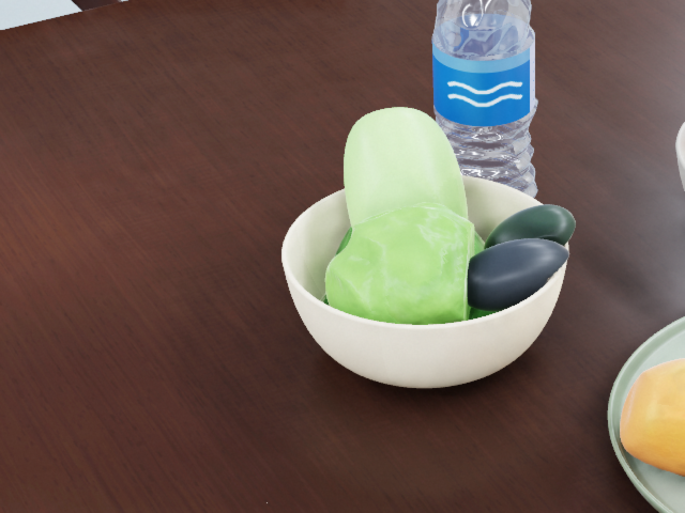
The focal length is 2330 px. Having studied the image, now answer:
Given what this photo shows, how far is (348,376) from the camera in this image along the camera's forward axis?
138.0cm

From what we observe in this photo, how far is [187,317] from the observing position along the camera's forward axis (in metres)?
1.440

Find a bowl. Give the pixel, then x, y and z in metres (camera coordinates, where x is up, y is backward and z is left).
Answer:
[340,333], at (-0.044, -1.330, 0.001)

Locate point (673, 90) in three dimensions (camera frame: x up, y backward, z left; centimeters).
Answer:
(11.8, -165.7, -23.6)

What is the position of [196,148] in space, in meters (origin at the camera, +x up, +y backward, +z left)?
(0.075, -1.617, 0.101)

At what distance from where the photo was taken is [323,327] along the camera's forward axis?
1.339 metres

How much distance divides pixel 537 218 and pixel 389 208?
9.0 centimetres

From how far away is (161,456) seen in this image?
1322 millimetres

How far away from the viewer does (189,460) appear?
131.9 cm

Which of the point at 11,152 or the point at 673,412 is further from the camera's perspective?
the point at 11,152

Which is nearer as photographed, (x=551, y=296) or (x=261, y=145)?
(x=551, y=296)

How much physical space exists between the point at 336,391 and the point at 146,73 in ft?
1.410

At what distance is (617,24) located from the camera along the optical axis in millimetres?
1746

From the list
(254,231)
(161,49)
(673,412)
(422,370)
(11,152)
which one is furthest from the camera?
(161,49)

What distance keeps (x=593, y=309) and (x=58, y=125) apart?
43.8 centimetres

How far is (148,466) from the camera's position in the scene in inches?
51.79

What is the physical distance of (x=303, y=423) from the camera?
1.343 m

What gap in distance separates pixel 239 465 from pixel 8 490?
13.0 cm
